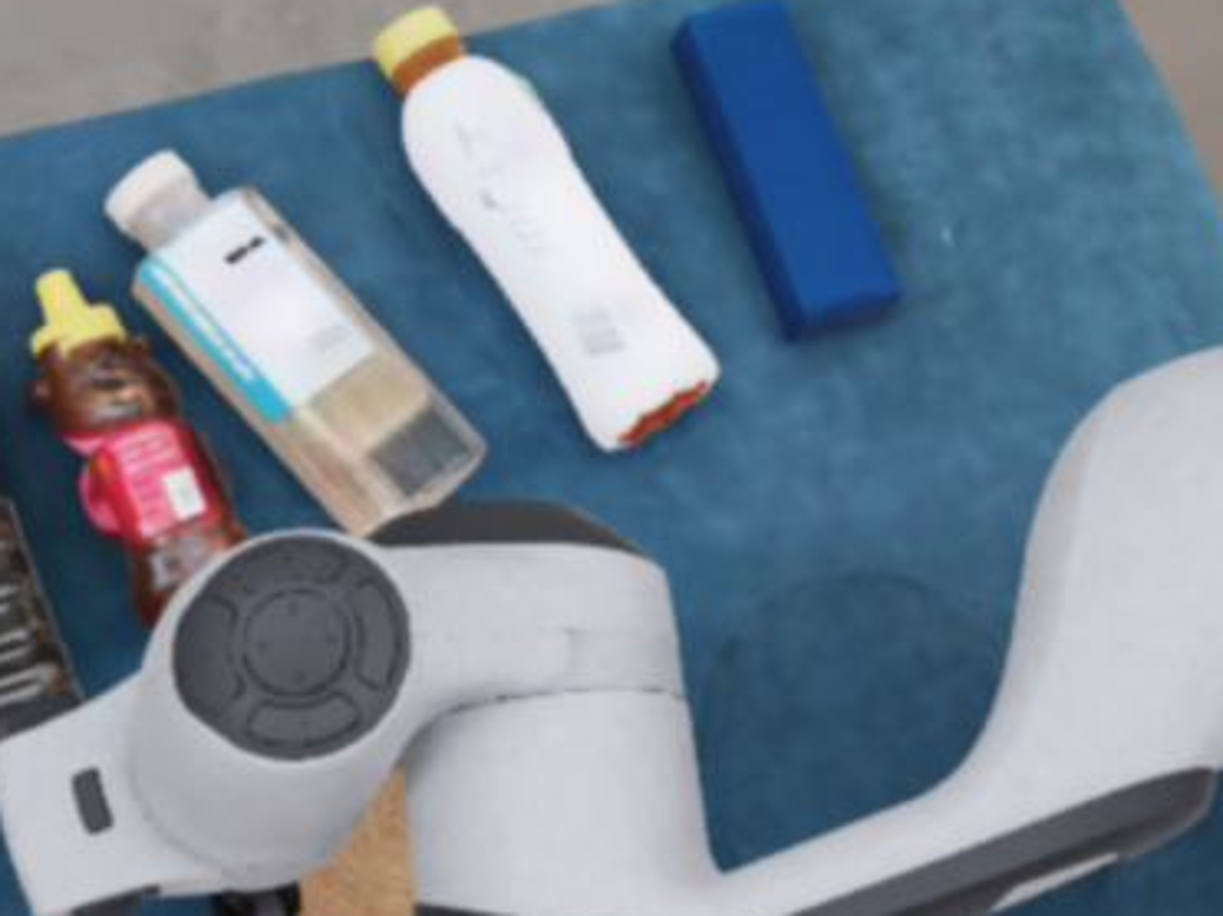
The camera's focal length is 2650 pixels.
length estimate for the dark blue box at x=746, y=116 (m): 0.170
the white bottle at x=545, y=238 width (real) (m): 0.058
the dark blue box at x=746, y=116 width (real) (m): 0.060
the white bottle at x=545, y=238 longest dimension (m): 0.207
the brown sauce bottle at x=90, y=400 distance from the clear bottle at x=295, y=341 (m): 0.091
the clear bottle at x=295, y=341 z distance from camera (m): 1.157
